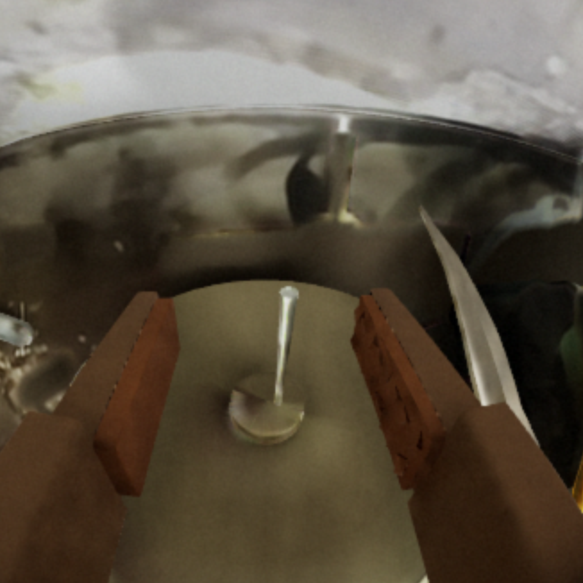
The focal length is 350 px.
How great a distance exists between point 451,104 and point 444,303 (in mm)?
89

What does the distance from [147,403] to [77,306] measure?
0.094 m

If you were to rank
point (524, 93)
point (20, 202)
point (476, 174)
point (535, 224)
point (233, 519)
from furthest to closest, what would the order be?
point (535, 224) > point (476, 174) > point (20, 202) > point (524, 93) > point (233, 519)

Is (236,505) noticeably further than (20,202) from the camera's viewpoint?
No

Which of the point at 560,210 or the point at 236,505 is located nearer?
the point at 236,505

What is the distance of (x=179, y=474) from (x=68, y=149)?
4.31 inches

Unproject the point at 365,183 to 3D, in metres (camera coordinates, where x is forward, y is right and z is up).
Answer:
(0.122, 0.028, 0.039)

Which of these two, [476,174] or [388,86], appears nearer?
[388,86]

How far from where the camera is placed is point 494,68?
73mm

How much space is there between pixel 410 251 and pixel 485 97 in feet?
0.231

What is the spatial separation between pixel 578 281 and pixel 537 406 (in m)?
0.125

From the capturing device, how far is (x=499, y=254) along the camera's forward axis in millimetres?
154

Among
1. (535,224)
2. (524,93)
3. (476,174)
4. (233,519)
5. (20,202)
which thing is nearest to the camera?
(233,519)

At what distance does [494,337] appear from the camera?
0.091 meters

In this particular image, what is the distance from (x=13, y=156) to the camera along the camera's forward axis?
0.094 m

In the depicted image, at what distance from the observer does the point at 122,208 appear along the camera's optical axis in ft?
0.367

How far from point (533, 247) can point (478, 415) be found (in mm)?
171

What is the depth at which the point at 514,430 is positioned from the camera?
1.20 inches

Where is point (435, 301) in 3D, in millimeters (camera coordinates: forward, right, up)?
(151, 66, -5)

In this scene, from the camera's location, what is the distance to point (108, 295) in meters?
0.118

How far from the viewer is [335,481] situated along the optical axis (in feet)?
0.206

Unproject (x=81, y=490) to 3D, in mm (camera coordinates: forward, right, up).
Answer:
(28, -21, -21)

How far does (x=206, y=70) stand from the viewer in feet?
0.255
